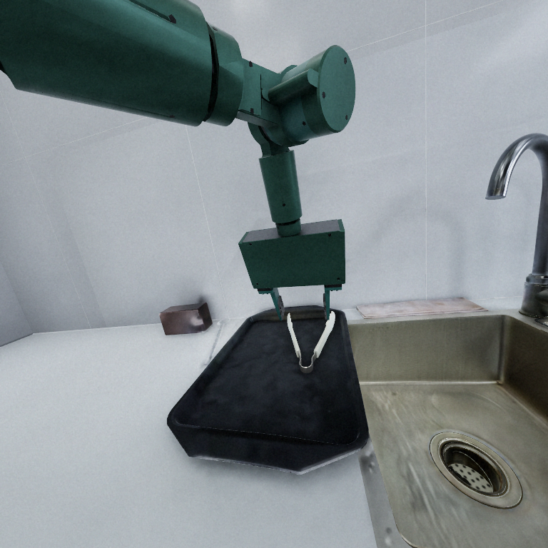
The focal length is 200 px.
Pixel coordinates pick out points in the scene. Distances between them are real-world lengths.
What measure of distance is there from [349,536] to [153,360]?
19.23 inches

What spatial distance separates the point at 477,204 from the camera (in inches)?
19.01

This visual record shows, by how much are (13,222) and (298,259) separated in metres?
1.119

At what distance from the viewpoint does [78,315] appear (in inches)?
31.17

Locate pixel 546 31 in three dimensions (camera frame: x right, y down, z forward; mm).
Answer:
(548, -489, 397)

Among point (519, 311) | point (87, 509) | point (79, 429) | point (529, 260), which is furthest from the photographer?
point (529, 260)

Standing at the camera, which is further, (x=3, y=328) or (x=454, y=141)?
(x=3, y=328)

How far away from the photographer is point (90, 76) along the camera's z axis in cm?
9.5

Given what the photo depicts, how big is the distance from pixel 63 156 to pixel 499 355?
1.359 meters

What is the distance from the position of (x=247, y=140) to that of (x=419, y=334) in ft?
2.209

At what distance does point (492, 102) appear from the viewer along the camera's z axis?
435 millimetres

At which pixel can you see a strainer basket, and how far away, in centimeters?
[474,466], 36.8 centimeters

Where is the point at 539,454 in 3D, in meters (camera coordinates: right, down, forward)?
(0.454, 0.309, 0.338)

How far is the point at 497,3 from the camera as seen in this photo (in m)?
0.400

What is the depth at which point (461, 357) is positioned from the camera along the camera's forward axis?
1.575ft

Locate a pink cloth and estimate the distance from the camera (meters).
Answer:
[467,305], 0.500 meters

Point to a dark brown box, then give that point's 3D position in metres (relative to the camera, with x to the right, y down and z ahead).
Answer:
(182, 322), at (-0.279, 0.149, 0.601)

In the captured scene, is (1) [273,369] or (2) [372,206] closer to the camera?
(1) [273,369]

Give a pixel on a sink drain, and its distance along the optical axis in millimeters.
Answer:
[511,496], 297 millimeters

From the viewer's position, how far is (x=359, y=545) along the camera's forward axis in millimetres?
164

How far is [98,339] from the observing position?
27.05 inches
